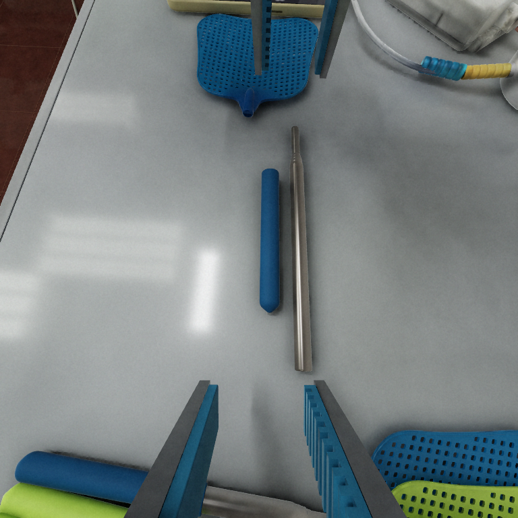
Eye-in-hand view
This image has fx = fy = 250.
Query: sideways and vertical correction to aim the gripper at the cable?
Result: Right by 17.3 centimetres and up by 18.7 centimetres
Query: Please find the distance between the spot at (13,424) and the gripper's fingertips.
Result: 15.1 centimetres
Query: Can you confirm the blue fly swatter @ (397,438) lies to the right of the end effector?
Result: Yes
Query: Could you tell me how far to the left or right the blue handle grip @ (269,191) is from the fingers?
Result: Right by 0.6 centimetres
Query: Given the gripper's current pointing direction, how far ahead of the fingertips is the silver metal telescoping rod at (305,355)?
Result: 5.2 centimetres
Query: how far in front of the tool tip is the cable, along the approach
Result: 10.6 centimetres
